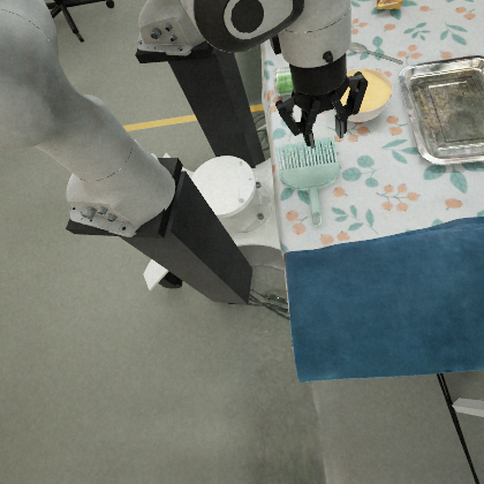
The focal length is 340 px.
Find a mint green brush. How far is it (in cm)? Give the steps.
Location: (310, 181)
Endpoints: (286, 186), (336, 179)
Span in the image = sqrt((336 - 286)^2 + (186 - 179)^2) = 50 px
Real span ≈ 9.4 cm
Distance from the camera = focal length * real span / span in the image = 340 * 9.4 / 50 = 63.9 cm
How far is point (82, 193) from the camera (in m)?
0.597
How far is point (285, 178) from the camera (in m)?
0.653
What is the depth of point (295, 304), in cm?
55.2
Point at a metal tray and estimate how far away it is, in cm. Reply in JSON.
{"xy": [462, 97], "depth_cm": 67.0}
